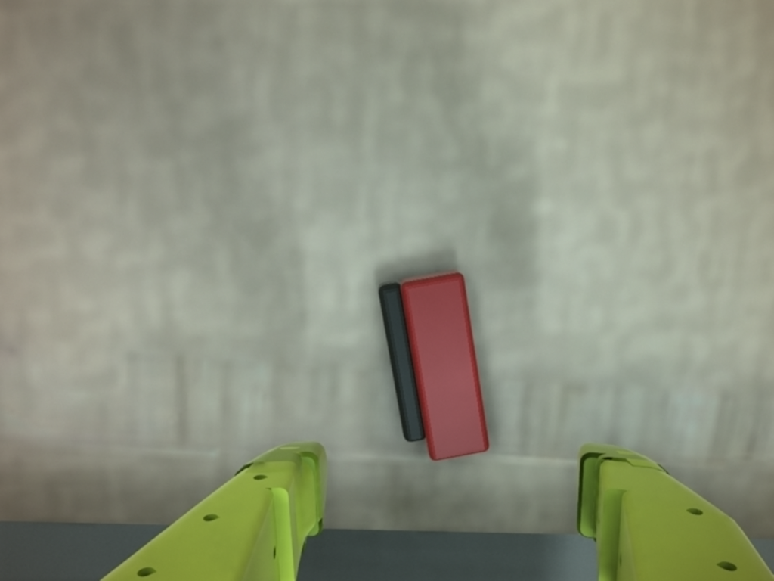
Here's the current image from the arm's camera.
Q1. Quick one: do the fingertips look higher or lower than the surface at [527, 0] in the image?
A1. The fingertips are lower in the image.

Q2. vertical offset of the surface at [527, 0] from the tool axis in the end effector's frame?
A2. The up/down offset of the surface at [527, 0] from the tool axis, in the gripper's own frame, is 6.9 cm up.

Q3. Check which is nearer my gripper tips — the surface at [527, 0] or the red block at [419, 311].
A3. It would be the red block at [419, 311].

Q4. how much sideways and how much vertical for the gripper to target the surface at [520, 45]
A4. 1.9 cm to the right and 6.2 cm up in the gripper's frame.

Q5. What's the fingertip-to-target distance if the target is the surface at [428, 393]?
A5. About 2.2 cm.

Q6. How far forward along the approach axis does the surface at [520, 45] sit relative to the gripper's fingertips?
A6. 3.3 cm forward.

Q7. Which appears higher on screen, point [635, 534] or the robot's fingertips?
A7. In the camera image, the robot's fingertips appear higher than point [635, 534].

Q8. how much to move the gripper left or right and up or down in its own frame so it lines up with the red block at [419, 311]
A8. In the gripper frame, pointing the fingers straight at the red block at [419, 311] calls for a shift of 0.2 cm to the right and 1.7 cm up.

